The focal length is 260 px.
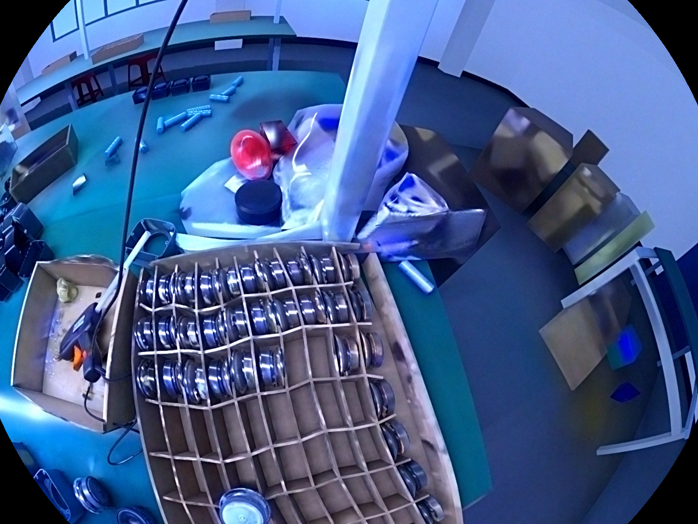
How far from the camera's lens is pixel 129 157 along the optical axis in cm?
42.3

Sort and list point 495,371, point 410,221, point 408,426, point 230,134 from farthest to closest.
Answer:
point 495,371 → point 230,134 → point 410,221 → point 408,426

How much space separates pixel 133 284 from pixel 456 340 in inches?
50.96

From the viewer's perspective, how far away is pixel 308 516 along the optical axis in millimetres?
203

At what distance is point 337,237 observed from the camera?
0.35 m

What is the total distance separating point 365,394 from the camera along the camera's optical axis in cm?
27.3

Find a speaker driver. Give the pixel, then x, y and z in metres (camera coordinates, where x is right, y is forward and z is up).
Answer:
[371, 355], at (0.026, 0.291, -0.108)

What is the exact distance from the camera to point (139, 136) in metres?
0.11

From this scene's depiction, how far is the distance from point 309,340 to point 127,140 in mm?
670

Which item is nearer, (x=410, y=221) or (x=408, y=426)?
(x=408, y=426)

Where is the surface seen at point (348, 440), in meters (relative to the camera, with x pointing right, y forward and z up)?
(-0.001, 0.266, -0.213)

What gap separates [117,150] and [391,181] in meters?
0.67

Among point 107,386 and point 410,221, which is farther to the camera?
point 410,221

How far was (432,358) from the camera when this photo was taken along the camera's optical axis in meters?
0.35

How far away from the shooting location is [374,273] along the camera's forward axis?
1.204 ft

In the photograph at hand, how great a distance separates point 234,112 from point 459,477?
2.900 feet

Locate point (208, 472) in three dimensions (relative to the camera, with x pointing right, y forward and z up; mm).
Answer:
(-147, 184, -220)

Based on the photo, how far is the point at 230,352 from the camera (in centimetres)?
25.3
